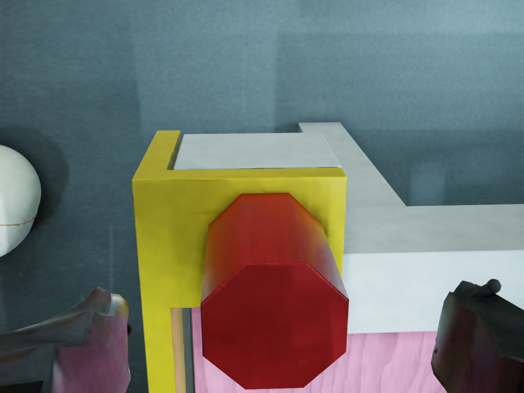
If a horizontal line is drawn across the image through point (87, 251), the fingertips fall below it.
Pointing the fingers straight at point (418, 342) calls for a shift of 1.4 in to the right and 1.2 in down.
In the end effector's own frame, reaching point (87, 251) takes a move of 3.2 in to the left, 2.5 in down and 6.2 in forward.
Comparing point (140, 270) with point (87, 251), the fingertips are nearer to point (140, 270).
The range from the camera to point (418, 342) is 5.6 in.
